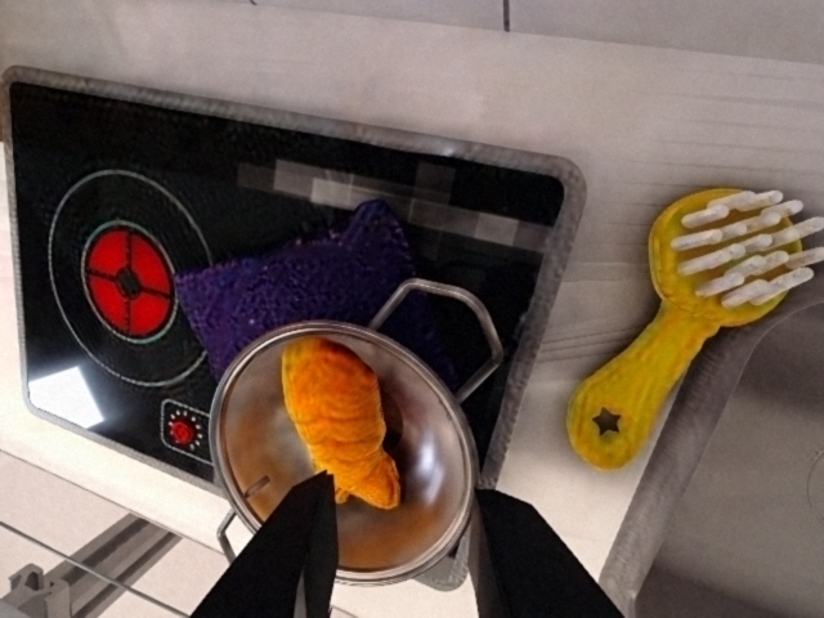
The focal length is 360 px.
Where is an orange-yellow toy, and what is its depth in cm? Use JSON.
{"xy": [321, 401], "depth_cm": 10.8}
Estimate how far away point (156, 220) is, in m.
0.169
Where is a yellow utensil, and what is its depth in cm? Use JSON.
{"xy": [730, 281], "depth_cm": 9.6}
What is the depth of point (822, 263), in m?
0.108
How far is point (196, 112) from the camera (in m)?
0.152
